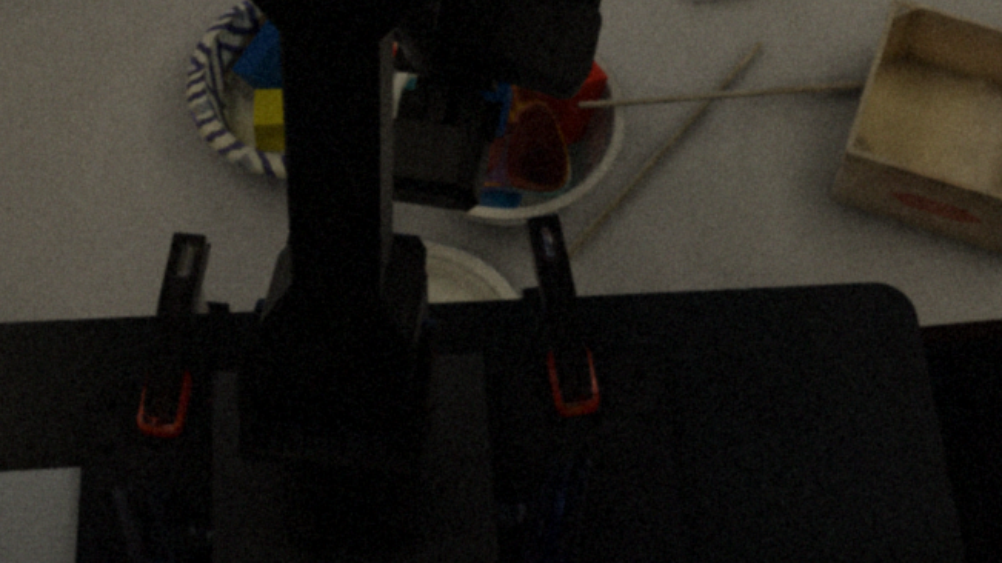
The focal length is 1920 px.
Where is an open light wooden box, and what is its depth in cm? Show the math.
Position in the image: (958, 100)
Opposite edges: (931, 230), (994, 24)
Size in the image = sqrt((994 - 931)**2 + (230 - 24)**2) = 215 px
Physical size ~ 14.5 cm
Distance from the camera = focal length * physical size / size in the image = 1920 * 14.5 / 215 = 129.5 cm
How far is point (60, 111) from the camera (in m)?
1.297
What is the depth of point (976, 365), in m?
2.025
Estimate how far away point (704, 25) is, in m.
1.350
